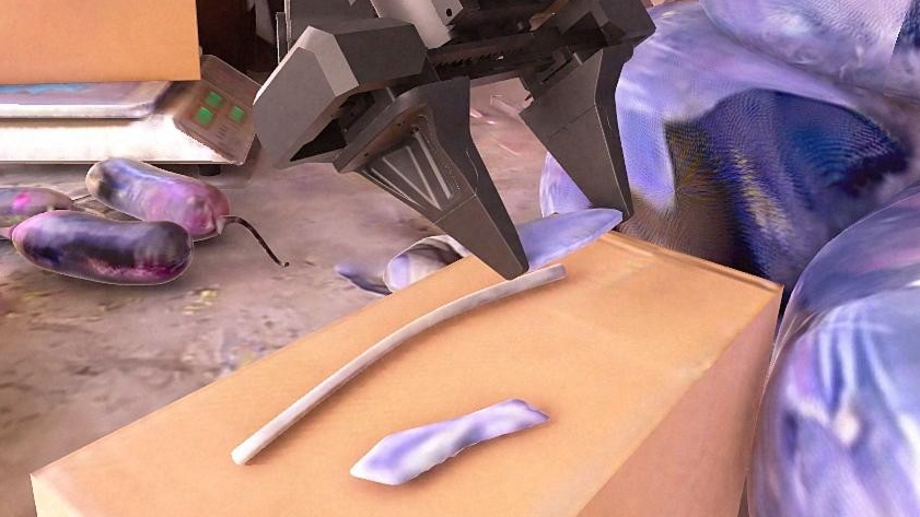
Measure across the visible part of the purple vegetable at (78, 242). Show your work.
Actual span ≈ 5.7 cm
Endpoints: (74, 277), (82, 212)
Span in pixels = √((82 - 74)² + (277 - 212)²) = 65 px
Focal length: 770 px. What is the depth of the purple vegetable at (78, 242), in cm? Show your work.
Distance = focal length × actual span / span in pixels = 770 × 5.7 / 65 = 67.5 cm
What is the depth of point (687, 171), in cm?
55.8
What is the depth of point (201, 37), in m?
1.23
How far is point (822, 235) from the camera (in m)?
0.50
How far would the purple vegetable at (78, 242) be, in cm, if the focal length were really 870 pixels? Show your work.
Distance = focal length × actual span / span in pixels = 870 × 5.7 / 65 = 76.3 cm
